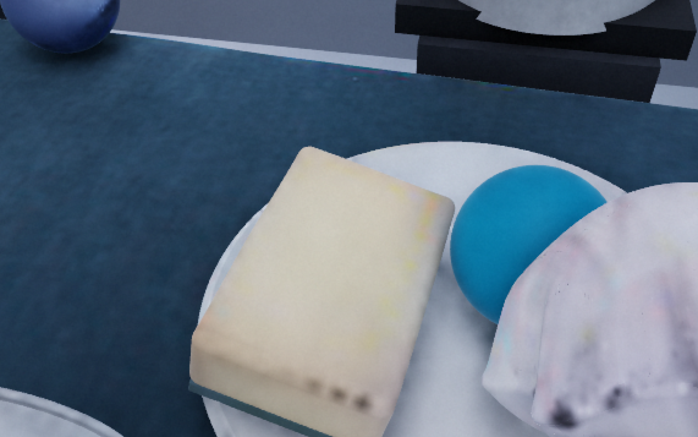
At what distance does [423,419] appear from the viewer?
0.27 metres

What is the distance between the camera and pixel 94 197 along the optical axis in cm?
36.3

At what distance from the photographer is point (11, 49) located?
1.489 ft

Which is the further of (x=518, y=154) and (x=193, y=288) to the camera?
(x=518, y=154)

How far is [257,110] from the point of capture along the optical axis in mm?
408

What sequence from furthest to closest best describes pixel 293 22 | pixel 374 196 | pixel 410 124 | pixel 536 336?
pixel 293 22
pixel 410 124
pixel 374 196
pixel 536 336

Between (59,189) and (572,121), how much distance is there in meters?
0.26

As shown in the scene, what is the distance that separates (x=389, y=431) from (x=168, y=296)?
110mm

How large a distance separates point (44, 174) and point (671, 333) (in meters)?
0.30

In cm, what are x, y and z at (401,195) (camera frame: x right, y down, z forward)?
(2.1, -0.9, 30.3)

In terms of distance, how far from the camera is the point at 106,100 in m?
0.42

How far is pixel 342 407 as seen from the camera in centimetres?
23.9

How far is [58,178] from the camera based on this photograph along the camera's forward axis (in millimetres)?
373

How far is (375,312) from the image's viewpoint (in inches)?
10.24

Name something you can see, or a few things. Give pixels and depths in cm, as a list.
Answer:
- sponge (360, 240): 28.2 cm

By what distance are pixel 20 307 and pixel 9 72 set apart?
0.581ft

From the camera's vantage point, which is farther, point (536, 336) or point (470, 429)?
point (470, 429)

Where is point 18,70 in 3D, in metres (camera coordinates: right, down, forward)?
(-0.185, -0.083, 0.439)
